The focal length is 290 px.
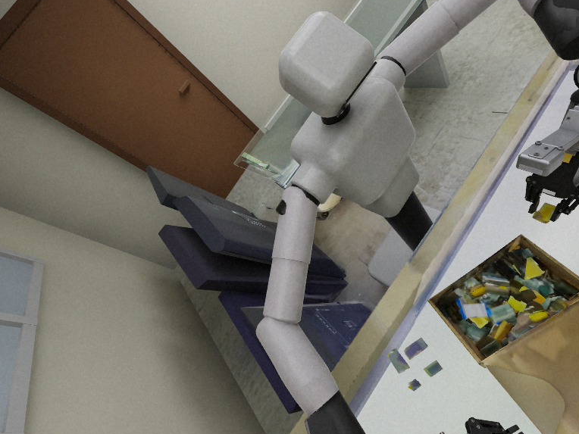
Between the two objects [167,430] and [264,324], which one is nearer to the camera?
[264,324]

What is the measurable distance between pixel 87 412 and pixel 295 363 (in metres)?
1.20

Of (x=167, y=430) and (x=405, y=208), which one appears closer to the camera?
(x=405, y=208)

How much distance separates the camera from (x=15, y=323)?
52.92 inches

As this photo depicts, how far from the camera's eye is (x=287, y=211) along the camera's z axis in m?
0.66

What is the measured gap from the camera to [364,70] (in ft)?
1.65

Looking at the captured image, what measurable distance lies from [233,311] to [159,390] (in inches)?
29.50

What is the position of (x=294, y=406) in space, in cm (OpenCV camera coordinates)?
(1.5, 58.5, 92.5)

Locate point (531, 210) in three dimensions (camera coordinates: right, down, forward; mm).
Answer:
(492, -16, 580)

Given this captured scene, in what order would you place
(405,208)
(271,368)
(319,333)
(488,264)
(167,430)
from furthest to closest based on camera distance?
(167,430) > (319,333) > (271,368) > (405,208) > (488,264)

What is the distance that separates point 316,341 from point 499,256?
2.374ft

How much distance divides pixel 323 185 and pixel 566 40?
472mm

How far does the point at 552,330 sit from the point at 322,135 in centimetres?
56.9

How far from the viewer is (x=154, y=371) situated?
1676 mm

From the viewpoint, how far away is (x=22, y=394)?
109.8cm

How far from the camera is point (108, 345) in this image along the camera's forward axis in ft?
5.35

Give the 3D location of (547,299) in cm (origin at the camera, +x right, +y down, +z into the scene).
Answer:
(50.0, 15.8, 56.2)

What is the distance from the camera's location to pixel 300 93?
535 mm

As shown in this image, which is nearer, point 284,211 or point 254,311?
point 284,211

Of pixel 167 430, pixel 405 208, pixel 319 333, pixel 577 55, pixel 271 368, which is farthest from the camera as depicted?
pixel 167 430

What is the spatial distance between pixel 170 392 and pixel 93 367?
1.349ft

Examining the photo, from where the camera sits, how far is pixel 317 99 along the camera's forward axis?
514 mm

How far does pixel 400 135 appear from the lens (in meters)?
0.69
